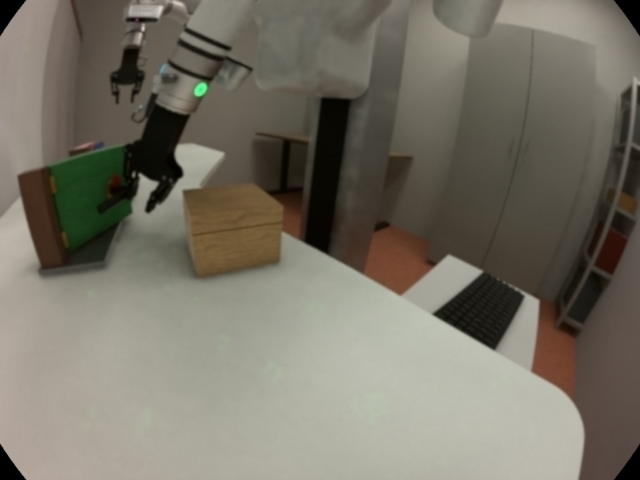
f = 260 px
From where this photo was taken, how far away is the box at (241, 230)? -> 26.5 cm
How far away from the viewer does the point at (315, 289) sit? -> 27.5 cm
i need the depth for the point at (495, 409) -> 14.4 cm
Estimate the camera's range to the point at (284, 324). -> 22.2 cm
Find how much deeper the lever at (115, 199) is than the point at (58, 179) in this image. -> 7.5 cm
